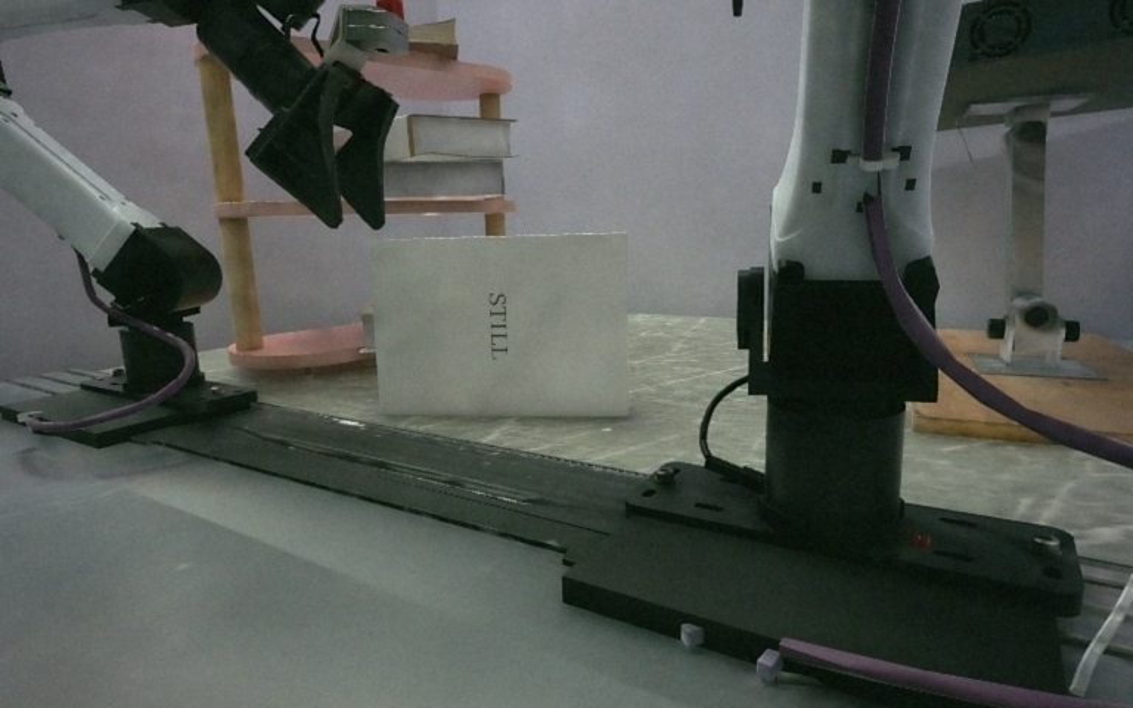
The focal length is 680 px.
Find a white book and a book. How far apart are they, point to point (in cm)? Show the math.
White book: pixel (450, 344), depth ≈ 59.0 cm
Book: pixel (427, 43), depth ≈ 75.0 cm
Difference across the image ≈ 34.0 cm
Depth difference = 75.0 - 59.0 = 16.0 cm
Total distance = sqrt(difference across the image^2 + depth difference^2) = sqrt(34.0^2 + 16.0^2) = 37.6 cm
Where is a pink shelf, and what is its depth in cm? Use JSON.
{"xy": [223, 165], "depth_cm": 73.8}
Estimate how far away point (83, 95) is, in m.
0.863
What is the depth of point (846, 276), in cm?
29.1
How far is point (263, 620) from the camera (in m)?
0.294
